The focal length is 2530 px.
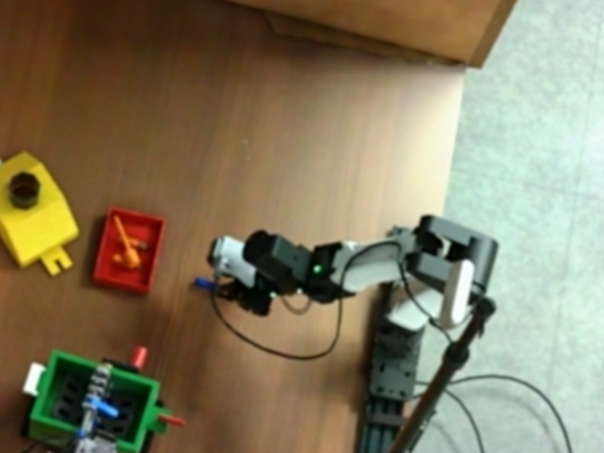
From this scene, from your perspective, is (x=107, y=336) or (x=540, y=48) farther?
(x=540, y=48)

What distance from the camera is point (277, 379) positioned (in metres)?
3.99

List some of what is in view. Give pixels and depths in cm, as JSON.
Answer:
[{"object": "yellow guard", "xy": [46, 228], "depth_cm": 398.2}, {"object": "green toy machine", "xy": [107, 379], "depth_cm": 383.2}]

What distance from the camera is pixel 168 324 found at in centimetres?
399.9

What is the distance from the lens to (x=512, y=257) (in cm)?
491.6

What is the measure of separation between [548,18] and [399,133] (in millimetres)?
1039

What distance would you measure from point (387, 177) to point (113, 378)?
595mm

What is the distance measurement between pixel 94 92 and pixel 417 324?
692 mm

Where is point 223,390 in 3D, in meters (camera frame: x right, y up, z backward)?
(-0.123, -0.257, -3.971)

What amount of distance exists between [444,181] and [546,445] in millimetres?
837

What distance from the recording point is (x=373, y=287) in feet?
13.33

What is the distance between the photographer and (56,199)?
397.6 centimetres

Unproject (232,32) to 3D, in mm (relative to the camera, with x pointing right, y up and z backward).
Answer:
(-115, 320, -4194)

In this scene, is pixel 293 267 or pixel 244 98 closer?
pixel 293 267

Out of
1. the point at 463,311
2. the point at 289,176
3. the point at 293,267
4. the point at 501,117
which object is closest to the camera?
the point at 463,311

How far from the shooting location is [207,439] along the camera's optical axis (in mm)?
3939

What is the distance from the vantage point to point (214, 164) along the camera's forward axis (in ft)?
13.47

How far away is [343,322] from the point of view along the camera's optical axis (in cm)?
403.6
